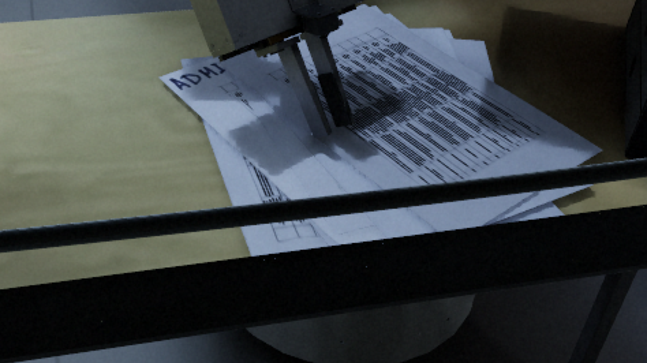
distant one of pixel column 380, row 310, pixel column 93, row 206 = Pixel column 380, row 310
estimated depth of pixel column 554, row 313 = 1.773 m
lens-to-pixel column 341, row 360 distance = 1.542 m
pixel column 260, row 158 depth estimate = 0.839 m
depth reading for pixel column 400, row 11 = 1.080 m
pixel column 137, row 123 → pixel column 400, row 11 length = 0.373 m
